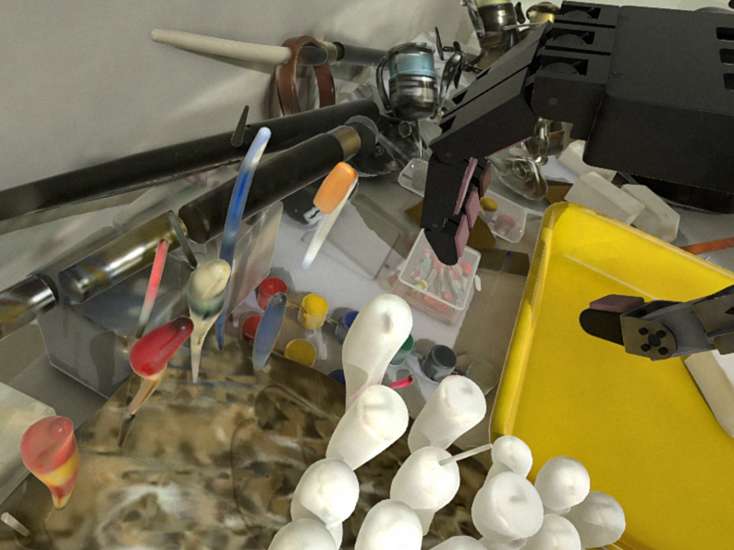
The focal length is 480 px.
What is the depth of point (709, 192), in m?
0.54
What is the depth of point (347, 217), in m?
0.41
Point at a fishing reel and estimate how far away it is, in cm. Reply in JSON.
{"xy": [393, 128], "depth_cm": 47.7}
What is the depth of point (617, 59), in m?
0.23
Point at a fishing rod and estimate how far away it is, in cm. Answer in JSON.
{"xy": [9, 309], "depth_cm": 19.1}
